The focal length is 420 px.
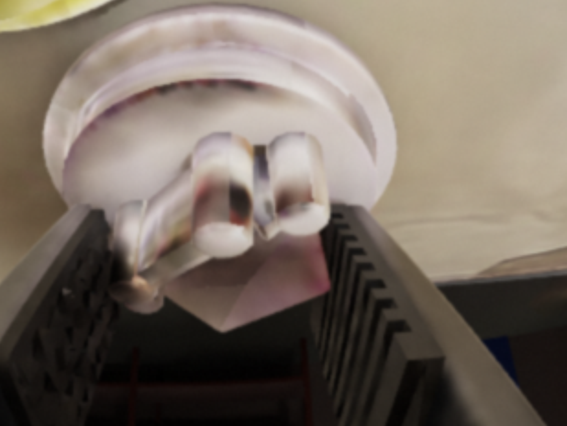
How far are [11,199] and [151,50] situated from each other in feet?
0.188

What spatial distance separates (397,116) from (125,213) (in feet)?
0.170

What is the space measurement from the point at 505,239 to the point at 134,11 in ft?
0.368

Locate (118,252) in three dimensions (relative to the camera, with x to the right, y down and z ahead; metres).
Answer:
(-0.027, 0.006, 0.065)

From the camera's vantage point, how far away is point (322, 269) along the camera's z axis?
65 mm

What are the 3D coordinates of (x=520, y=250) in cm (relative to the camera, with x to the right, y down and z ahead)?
(7.6, 1.1, 12.2)

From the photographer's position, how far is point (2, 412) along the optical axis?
3.1cm

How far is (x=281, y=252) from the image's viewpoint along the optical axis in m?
0.066

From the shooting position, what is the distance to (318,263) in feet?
0.213

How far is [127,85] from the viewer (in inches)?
2.16

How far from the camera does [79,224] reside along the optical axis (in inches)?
2.31

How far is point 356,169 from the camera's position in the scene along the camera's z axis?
0.068 m

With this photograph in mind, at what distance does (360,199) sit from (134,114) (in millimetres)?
41

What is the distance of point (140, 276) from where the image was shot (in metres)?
0.063

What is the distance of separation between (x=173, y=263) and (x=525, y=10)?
0.069m

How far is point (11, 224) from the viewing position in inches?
3.65

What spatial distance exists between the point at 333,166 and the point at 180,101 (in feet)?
0.086

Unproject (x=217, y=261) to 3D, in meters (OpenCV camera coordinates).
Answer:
(-0.011, 0.008, 0.071)
